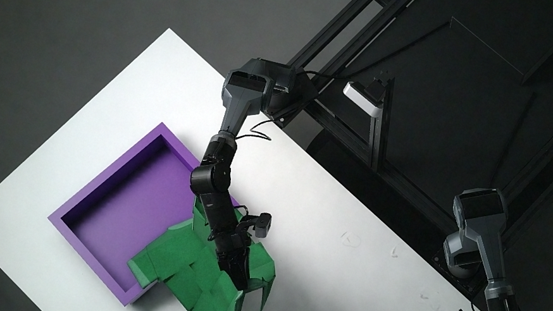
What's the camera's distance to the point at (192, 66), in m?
3.09 meters
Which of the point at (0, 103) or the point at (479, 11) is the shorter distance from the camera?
The point at (479, 11)
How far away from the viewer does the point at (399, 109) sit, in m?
3.06 meters
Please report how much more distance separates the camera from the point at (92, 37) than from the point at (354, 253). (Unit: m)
1.04 meters
